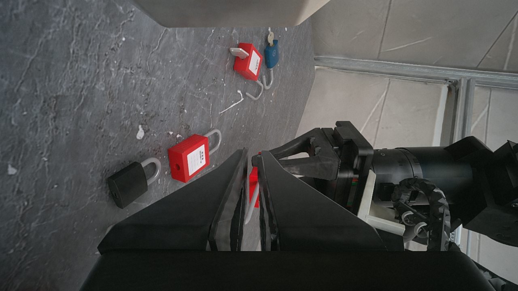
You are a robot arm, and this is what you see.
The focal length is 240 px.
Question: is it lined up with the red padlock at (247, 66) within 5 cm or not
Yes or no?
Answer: yes

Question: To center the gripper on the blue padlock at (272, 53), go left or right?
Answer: right

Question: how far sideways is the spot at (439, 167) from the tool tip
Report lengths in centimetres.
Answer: 17.1 right

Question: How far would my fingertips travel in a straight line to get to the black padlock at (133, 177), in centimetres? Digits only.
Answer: 13.9

